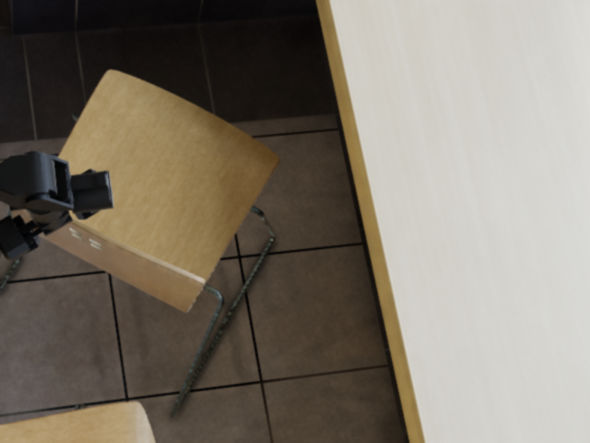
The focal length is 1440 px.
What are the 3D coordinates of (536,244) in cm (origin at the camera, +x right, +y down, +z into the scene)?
(43.7, 4.1, 260.7)

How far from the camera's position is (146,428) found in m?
2.651

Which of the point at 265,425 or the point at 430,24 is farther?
the point at 265,425

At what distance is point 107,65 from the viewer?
11.274 ft

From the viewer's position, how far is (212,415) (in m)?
3.143

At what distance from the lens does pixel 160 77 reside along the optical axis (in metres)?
3.447

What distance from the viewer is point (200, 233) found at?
9.280ft

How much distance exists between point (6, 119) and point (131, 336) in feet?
1.965

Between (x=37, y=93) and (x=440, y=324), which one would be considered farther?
(x=37, y=93)

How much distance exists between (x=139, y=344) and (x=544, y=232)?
1.007m

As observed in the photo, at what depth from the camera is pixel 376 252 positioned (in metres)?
2.598

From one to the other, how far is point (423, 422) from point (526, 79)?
71.7cm

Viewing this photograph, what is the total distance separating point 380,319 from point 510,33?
0.813 metres

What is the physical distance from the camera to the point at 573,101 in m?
2.740

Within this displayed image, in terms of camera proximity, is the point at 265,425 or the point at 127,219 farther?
the point at 265,425

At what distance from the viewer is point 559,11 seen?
2.816 metres

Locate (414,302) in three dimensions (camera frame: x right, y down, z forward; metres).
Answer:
(0.209, 0.142, 2.523)

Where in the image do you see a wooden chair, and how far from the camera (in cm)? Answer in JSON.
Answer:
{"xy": [164, 205], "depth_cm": 283.7}
